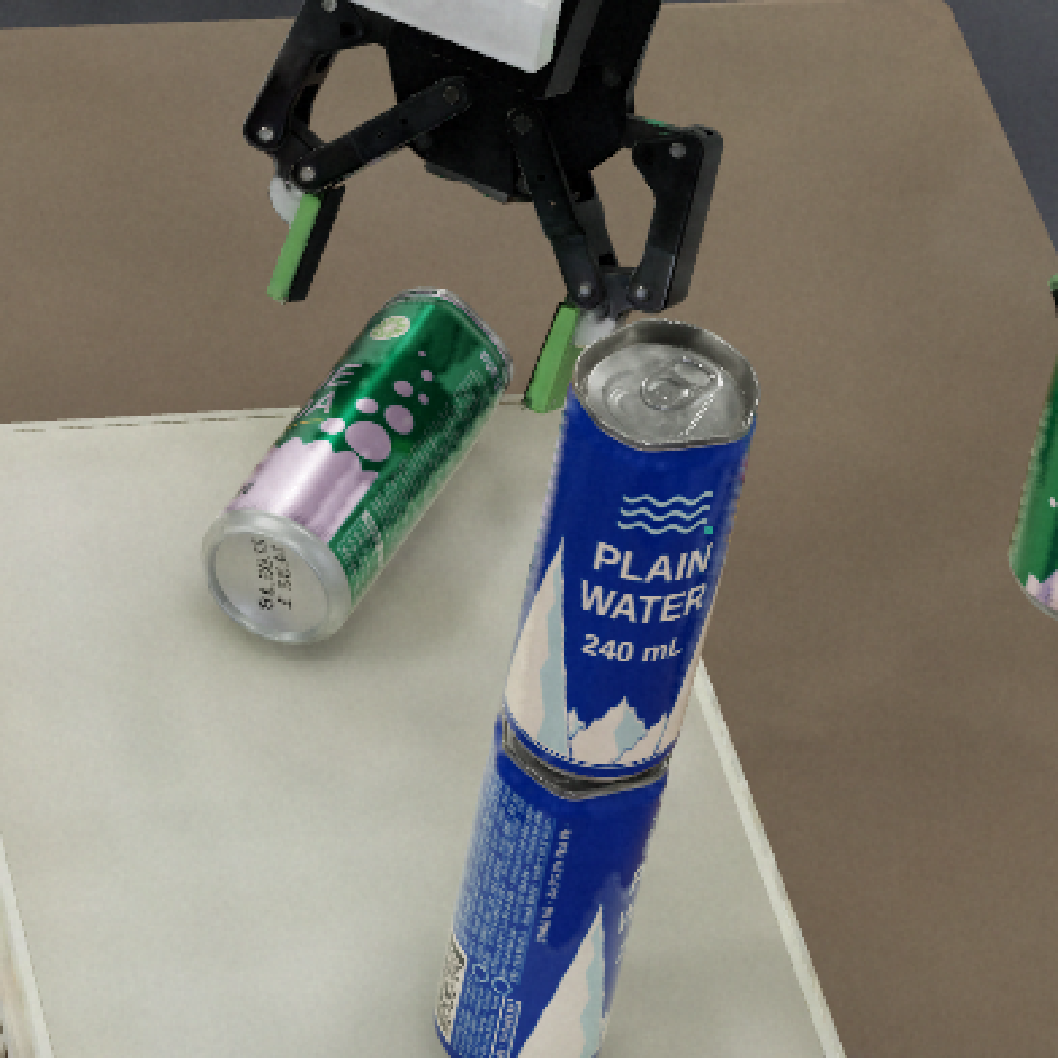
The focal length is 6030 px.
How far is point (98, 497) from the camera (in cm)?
197.2
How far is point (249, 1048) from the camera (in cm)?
181.1
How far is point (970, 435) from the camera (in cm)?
236.1
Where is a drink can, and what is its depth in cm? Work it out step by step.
Position in the image: (570, 881)
Opposite edges: (458, 885), (631, 927)
Size in the image = √((631 − 458)² + (927 − 885)²) = 178 px
Real size ≈ 5.2 cm
Depth = focal length × real size ÷ size in the image = 6030 × 5.2 ÷ 178 = 176.2 cm
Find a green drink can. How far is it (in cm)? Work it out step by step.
Position in the image: (309, 508)
Opposite edges: (292, 418), (421, 515)
Size in the image = √((421 − 292)² + (515 − 418)²) = 161 px
Real size ≈ 5.2 cm
Depth = focal length × real size ÷ size in the image = 6030 × 5.2 ÷ 161 = 194.8 cm
